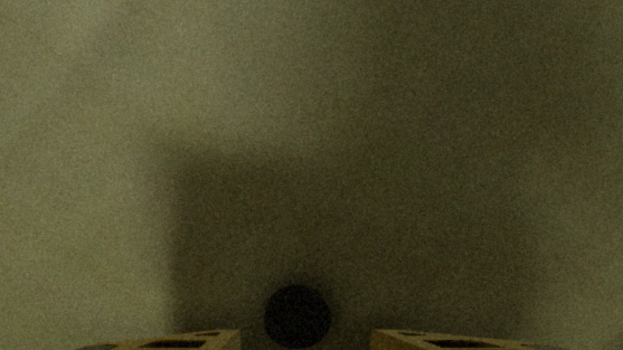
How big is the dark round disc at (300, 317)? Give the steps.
True size ≈ 1.9 cm
Edges: (263, 317), (330, 317)
Size in the image = 330 - 263 = 67 px
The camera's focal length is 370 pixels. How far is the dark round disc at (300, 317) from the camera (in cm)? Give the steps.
Distance = focal length * true size / size in the image = 370 * 1.9 / 67 = 10.5 cm
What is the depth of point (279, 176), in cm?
9.8
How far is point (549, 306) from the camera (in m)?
0.108
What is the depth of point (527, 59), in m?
0.093
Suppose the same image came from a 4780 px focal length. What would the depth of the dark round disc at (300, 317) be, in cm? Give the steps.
Distance = focal length * true size / size in the image = 4780 * 1.9 / 67 = 135.6 cm
